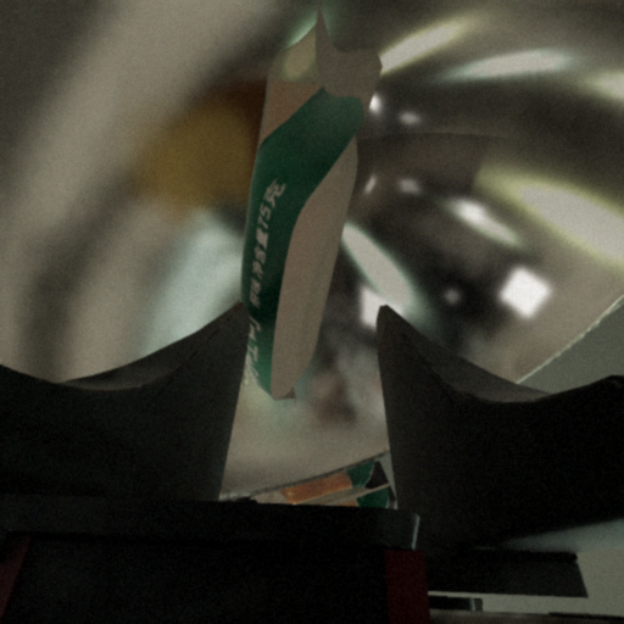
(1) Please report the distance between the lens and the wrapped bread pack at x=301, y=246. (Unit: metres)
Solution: 0.118 metres.
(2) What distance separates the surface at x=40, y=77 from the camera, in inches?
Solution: 4.4 inches.
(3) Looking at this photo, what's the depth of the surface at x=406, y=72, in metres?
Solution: 0.191 metres.
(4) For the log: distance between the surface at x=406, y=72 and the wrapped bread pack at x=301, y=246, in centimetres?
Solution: 12.9 centimetres.
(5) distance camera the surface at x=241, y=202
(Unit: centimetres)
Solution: 23.6 centimetres.
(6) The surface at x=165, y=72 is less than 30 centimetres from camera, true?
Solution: Yes.
